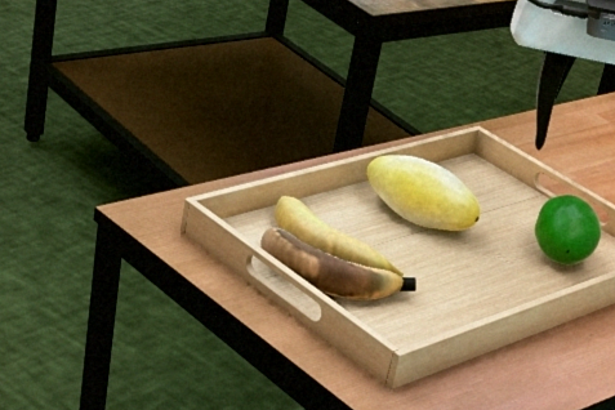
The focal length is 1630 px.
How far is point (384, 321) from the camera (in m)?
1.484
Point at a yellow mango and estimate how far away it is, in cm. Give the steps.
Pixel: (408, 187)
Endpoints: (368, 165), (478, 220)
Size in the image = sqrt((478 - 368)**2 + (220 - 165)**2) = 123 px
Physical size ~ 12.8 cm
Distance = focal length * physical size / size in the image = 1630 * 12.8 / 123 = 169.6 cm
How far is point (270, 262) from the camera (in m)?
1.485
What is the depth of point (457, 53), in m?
3.400
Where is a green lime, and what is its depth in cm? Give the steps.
Pixel: (560, 219)
Endpoints: (547, 200), (586, 258)
Size in the image = sqrt((586 - 547)**2 + (258 - 200)**2) = 70 px
Physical size ~ 7.1 cm
Distance = focal length * physical size / size in the image = 1630 * 7.1 / 70 = 165.3 cm
